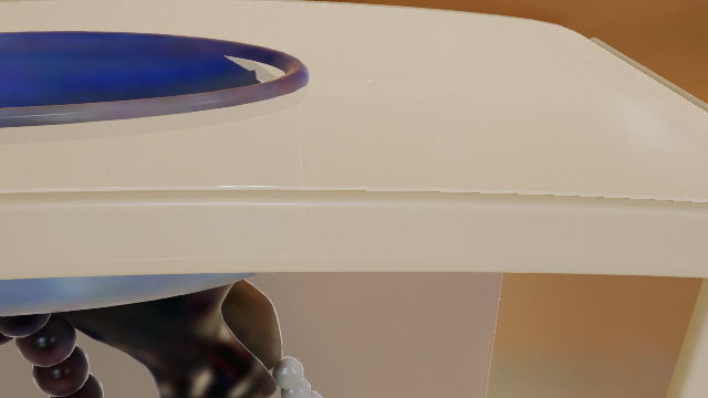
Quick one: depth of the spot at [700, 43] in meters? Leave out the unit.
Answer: 0.096
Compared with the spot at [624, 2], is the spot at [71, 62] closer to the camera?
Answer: Yep
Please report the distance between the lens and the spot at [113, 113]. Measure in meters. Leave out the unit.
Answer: 0.044
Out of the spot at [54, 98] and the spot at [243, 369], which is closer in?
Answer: spot at [54, 98]
